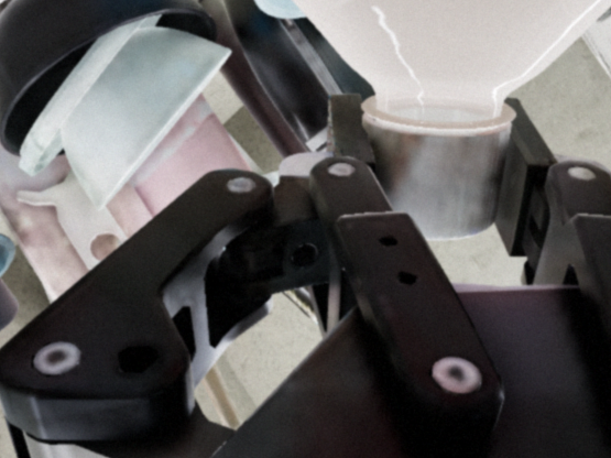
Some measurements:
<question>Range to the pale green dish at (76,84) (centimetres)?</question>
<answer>40.5</answer>
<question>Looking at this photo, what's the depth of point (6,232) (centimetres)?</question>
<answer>87.2</answer>
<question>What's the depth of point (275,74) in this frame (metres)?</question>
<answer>0.485</answer>
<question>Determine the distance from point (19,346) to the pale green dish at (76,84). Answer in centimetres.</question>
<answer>34.9</answer>
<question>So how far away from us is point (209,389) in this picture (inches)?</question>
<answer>23.3</answer>
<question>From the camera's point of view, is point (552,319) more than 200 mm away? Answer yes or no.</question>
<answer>no</answer>
